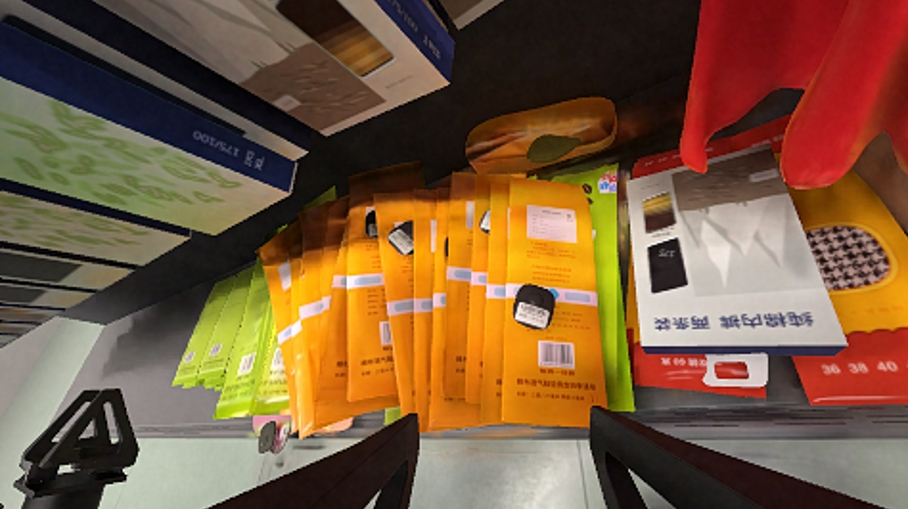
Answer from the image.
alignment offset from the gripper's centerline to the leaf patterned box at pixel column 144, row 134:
left 8.7 inches, up 4.7 inches
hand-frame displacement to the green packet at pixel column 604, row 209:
right 5.4 inches, up 3.0 inches, forward 12.1 inches
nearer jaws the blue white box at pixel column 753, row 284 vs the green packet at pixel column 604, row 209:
the blue white box
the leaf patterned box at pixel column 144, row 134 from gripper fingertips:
10.8 inches
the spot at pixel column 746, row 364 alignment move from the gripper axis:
right 8.5 inches, down 2.2 inches
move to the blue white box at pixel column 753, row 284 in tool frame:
right 8.5 inches, up 0.5 inches, forward 6.5 inches
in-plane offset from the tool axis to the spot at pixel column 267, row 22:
left 4.8 inches, up 6.7 inches
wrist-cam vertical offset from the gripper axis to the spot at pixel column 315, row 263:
up 0.4 inches
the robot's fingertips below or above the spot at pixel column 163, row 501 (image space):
above
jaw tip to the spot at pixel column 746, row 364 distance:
10.8 inches
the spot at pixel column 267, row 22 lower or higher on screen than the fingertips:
higher
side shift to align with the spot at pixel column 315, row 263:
left 9.1 inches
